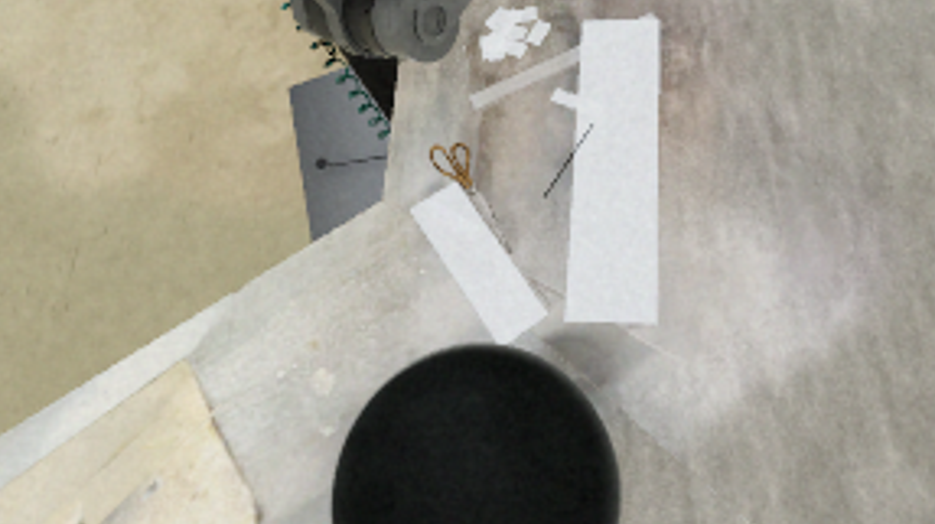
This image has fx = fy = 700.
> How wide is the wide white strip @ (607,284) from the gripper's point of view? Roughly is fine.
Around 0.12 m, I'd say.
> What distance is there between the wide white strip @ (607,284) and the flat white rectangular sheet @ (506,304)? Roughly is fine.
That's roughly 0.13 m.
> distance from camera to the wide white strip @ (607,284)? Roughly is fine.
I'd estimate 0.91 m.
